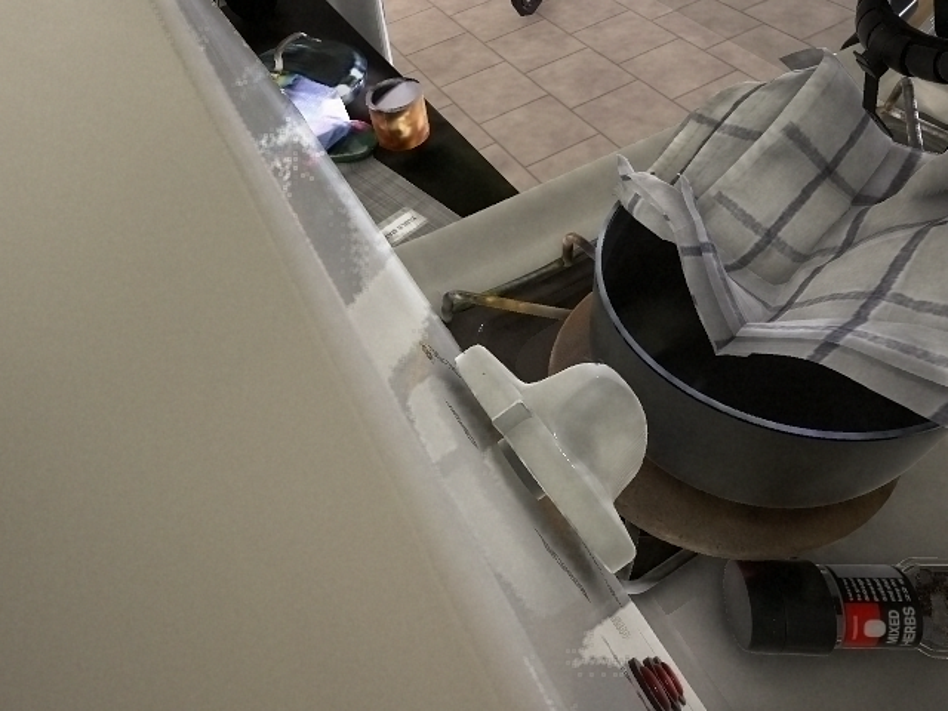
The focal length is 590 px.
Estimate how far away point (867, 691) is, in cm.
26.7
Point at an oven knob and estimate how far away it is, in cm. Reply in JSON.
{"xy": [590, 425], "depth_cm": 10.7}
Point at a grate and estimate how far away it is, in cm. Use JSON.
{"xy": [587, 246], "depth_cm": 39.9}
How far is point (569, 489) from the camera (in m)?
0.096
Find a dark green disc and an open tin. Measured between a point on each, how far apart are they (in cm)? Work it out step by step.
Dark green disc: at (341, 153), depth ≈ 80.2 cm
Open tin: at (403, 99), depth ≈ 84.5 cm
Offset across the image ≈ 12.1 cm
Depth offset = 84.5 − 80.2 = 4.3 cm
Distance = √(offset across the image² + depth offset²) = √(12.1² + 4.3²) = 12.8 cm
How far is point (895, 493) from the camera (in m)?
0.317
